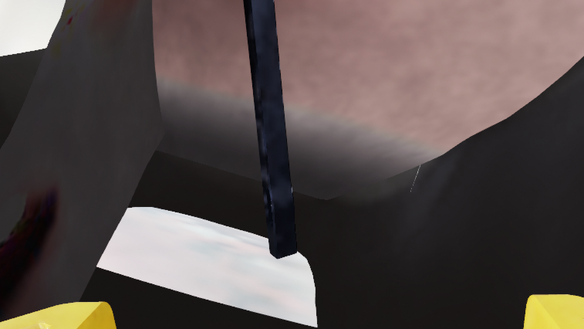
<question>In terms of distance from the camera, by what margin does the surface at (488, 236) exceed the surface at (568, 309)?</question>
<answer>My estimate is 25.2 cm.</answer>
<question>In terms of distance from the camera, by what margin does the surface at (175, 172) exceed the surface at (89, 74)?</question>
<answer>My estimate is 13.6 cm.</answer>
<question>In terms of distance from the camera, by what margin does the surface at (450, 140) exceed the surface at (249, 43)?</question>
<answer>My estimate is 7.5 cm.</answer>
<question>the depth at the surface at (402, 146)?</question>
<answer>Maybe 43.2 cm.</answer>
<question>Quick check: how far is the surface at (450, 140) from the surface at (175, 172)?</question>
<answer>That's roughly 16.2 cm.</answer>
